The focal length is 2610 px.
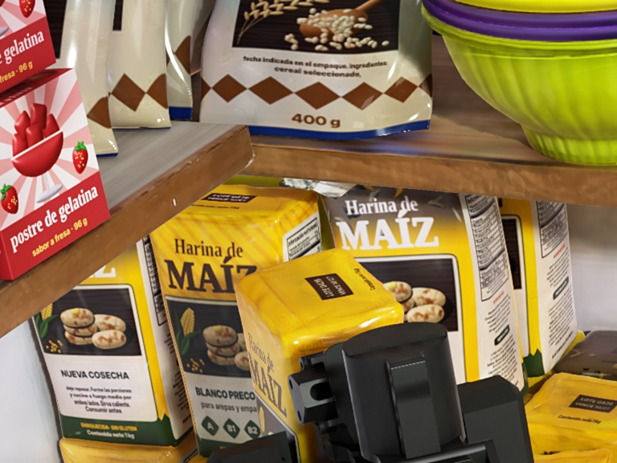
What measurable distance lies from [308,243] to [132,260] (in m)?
0.126

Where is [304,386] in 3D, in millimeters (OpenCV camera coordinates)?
(-2, 85, 1443)

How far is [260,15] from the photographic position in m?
1.695

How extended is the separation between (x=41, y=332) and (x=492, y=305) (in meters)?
0.327

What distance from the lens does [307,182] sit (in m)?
1.683

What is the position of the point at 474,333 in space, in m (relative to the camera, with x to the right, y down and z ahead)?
(0.112, 0.069, 1.766)

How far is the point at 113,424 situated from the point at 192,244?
17.4cm

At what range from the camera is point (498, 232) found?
177.9 cm

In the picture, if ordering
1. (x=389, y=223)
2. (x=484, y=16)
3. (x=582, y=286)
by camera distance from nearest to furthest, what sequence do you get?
1. (x=484, y=16)
2. (x=389, y=223)
3. (x=582, y=286)

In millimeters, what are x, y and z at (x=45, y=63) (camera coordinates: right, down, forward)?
(-153, -97, 1515)

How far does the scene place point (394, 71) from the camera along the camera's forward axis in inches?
65.12

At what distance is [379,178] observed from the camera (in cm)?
165.5

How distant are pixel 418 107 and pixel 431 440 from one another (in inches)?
13.99

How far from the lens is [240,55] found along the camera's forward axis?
5.571 feet

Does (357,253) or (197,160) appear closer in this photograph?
(197,160)

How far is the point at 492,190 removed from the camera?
1615mm

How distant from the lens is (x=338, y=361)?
145.8 cm

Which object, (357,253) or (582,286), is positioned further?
(582,286)

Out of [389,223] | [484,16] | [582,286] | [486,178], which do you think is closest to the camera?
[484,16]

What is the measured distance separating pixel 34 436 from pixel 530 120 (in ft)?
1.705

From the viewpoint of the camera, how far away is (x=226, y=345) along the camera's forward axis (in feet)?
5.866

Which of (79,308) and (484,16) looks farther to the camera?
(79,308)

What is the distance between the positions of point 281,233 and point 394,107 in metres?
0.135
